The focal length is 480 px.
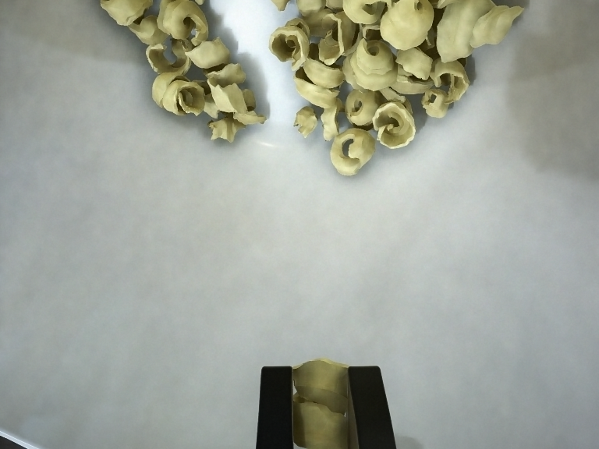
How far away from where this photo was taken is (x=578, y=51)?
0.153 meters

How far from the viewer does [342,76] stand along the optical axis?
222 mm

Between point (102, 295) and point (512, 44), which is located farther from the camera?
point (102, 295)

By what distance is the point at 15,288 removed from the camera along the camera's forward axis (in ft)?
0.629

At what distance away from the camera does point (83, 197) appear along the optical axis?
217mm

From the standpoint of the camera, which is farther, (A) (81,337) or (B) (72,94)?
(B) (72,94)

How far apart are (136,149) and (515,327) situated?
18.3 cm

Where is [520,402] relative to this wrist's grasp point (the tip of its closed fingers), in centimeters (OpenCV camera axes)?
(6.3, 1.4, 3.3)

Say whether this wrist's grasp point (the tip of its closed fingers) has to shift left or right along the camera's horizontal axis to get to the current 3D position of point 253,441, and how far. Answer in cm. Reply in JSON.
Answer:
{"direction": "left", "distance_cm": 2.3}

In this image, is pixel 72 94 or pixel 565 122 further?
pixel 72 94

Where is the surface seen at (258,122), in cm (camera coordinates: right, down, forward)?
(-2.2, -5.4, 25.4)

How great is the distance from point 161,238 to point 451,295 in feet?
0.434

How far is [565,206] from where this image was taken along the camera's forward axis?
0.155 meters

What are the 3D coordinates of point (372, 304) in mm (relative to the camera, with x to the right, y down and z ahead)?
(31, 33, 202)

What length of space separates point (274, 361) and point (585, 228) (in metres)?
0.125

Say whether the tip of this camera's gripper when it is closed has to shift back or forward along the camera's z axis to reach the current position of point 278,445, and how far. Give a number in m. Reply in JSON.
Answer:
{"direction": "back", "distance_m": 0.025}

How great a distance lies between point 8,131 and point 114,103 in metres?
0.050

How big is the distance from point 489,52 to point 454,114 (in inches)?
1.11

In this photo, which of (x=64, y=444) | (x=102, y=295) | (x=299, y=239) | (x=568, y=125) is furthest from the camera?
(x=299, y=239)

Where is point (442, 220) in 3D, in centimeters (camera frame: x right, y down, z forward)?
(5.9, -0.1, 20.0)

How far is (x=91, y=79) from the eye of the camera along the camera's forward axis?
224mm

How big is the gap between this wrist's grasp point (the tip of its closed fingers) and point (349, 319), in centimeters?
8.9

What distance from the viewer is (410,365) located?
180 millimetres

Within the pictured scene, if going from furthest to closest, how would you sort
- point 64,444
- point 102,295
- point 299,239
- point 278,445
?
point 299,239, point 102,295, point 64,444, point 278,445

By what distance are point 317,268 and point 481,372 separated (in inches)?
3.37

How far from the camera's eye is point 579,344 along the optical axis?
0.140 meters

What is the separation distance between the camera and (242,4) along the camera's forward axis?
0.224 meters
